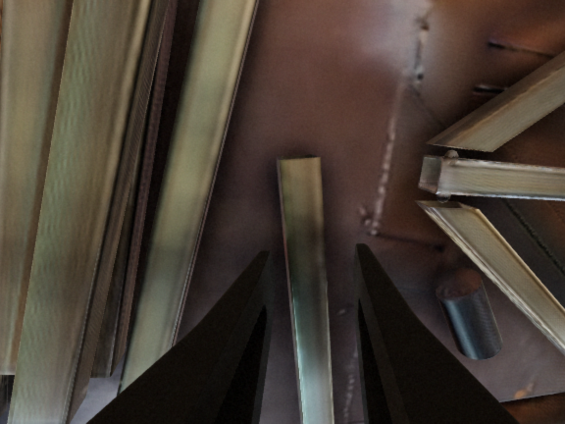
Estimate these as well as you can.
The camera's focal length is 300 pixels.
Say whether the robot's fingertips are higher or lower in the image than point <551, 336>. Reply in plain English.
In the image, the robot's fingertips appear higher than point <551, 336>.
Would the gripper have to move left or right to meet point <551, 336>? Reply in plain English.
With respect to the fingers, point <551, 336> is located on the right.
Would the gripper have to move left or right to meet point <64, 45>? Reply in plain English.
With respect to the fingers, point <64, 45> is located on the left.
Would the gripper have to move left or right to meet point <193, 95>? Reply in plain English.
With respect to the fingers, point <193, 95> is located on the left.
